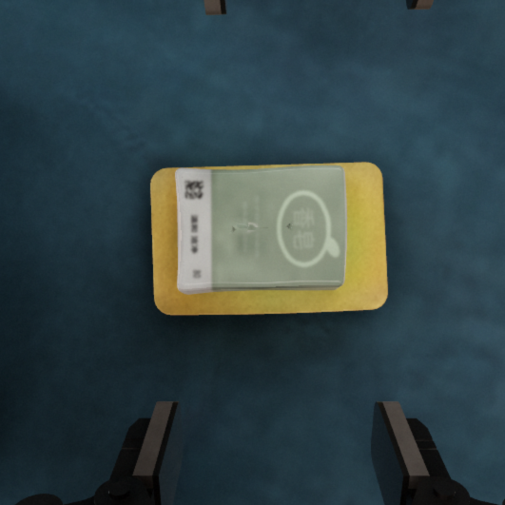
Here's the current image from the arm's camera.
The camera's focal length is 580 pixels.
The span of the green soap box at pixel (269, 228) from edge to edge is 7.2cm.
